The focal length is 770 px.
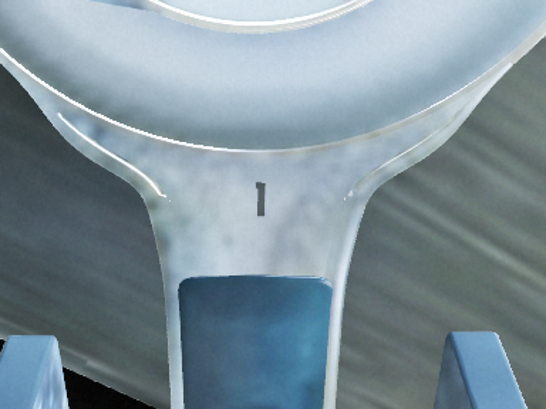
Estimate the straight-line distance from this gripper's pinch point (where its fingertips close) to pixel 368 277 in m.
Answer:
0.054

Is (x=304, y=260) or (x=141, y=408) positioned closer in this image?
(x=304, y=260)

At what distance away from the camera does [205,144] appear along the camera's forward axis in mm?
100

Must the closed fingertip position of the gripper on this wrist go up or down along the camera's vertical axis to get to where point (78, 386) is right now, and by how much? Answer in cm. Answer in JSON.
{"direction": "down", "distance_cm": 3.0}

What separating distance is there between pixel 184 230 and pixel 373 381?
96 mm

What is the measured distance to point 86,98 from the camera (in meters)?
0.097

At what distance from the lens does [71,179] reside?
154mm

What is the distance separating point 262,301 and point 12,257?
75mm

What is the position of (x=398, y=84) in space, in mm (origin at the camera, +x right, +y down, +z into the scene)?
(17, -16, 105)

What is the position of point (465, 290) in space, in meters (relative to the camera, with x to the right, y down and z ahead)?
(0.043, 0.019, 0.173)

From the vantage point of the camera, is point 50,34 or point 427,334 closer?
point 50,34

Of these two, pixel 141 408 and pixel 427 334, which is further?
pixel 141 408

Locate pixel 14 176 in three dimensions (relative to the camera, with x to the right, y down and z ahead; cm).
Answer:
(-5.2, -0.6, 15.3)

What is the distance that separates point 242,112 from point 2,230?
0.076m

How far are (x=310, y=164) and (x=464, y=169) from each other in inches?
2.55

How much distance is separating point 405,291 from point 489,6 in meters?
0.083

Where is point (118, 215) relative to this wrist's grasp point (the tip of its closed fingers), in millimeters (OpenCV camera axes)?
(-29, -23, 36)

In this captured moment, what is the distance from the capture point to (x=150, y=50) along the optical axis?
0.116 meters

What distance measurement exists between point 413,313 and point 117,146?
0.323 feet

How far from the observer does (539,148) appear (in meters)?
0.155

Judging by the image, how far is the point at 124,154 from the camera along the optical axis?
0.099 meters

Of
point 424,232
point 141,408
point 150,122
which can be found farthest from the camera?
point 141,408

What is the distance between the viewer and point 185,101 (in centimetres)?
10.8

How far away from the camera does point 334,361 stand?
0.122 metres

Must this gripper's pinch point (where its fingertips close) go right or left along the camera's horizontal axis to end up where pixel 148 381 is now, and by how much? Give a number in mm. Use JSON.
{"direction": "left", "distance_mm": 26}

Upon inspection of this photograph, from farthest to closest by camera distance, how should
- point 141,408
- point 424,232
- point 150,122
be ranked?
point 141,408
point 424,232
point 150,122

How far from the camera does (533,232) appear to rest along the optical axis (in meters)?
0.165
